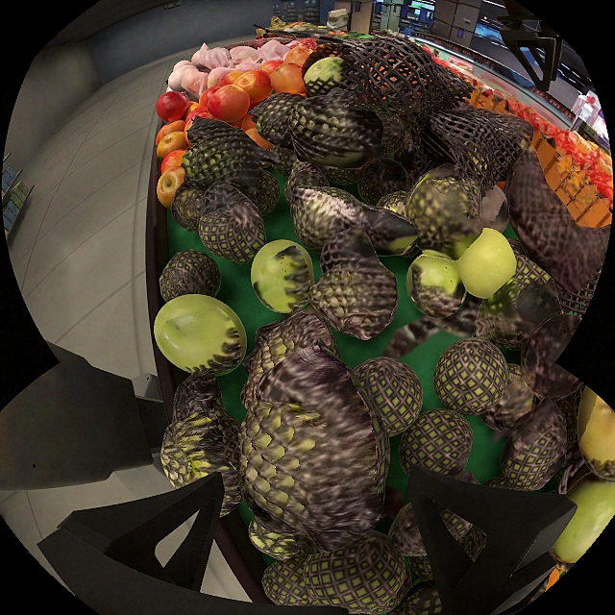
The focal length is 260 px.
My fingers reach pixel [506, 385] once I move 18.1 centimetres right, 0.6 centimetres up and 8.1 centimetres forward.
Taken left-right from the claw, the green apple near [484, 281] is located 15.9 centimetres right.
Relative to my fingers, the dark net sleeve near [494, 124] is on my right.
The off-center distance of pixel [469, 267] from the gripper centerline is 14.6 centimetres right.
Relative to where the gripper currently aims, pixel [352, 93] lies 3.9 centimetres right and 28.4 centimetres up.
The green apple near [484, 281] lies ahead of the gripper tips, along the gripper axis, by 10.1 centimetres.
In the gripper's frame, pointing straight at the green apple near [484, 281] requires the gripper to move up.
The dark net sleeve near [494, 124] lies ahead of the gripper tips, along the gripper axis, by 7.1 centimetres.
